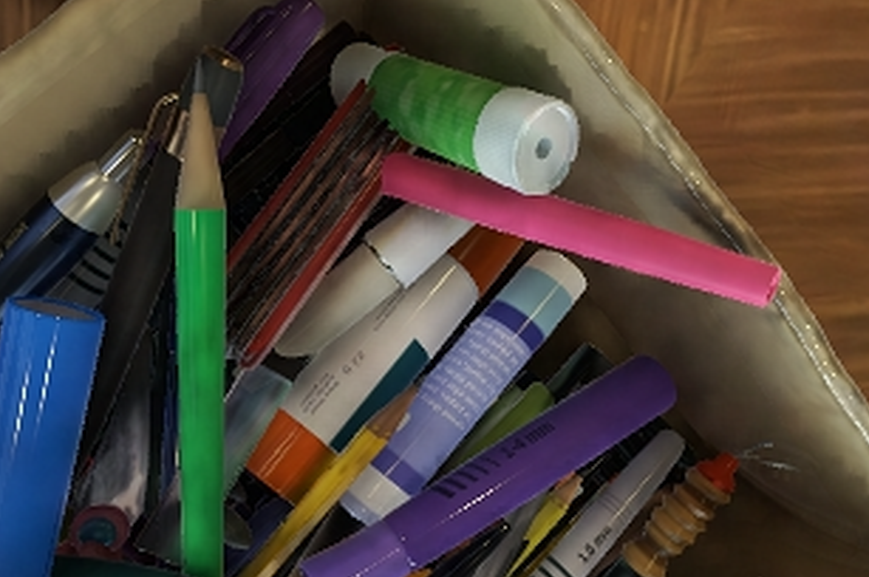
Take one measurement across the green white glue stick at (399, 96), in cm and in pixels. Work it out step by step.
Real span ≈ 1.7 cm
Opposite edges: (390, 128), (412, 57)
Span in pixels = sqrt((412 - 390)^2 + (128 - 57)^2) = 74 px
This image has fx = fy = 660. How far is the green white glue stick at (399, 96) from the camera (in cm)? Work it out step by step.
Distance from the camera = focal length * real span / span in pixels = 660 * 1.7 / 74 = 15.2 cm
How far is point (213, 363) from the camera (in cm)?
13.7
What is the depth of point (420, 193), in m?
0.15
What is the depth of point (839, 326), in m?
0.25
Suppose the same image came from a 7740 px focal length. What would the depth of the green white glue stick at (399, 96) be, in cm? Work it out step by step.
Distance from the camera = focal length * real span / span in pixels = 7740 * 1.7 / 74 = 177.8 cm
